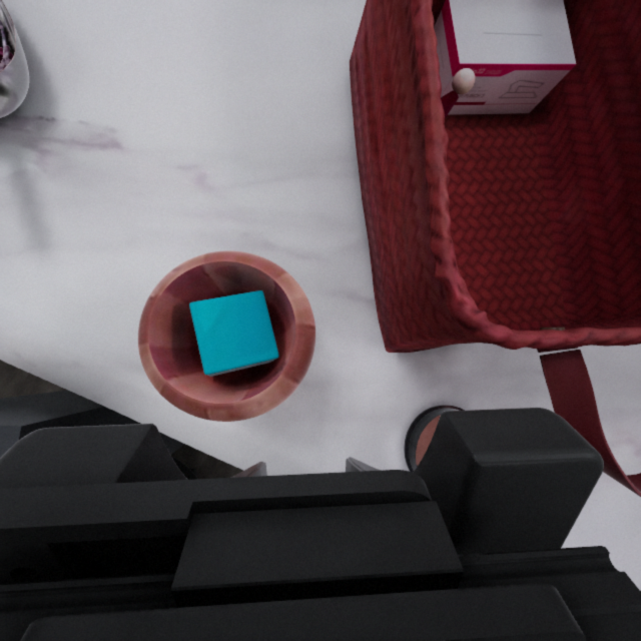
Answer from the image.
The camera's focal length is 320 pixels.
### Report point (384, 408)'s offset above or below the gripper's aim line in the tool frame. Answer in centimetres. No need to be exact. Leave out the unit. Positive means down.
+9

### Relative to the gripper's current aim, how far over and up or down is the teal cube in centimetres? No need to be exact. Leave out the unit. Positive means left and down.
+4, -5

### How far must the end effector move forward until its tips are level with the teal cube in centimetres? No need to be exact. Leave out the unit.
5

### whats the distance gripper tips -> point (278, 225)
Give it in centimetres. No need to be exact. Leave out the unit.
25

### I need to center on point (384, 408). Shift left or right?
right

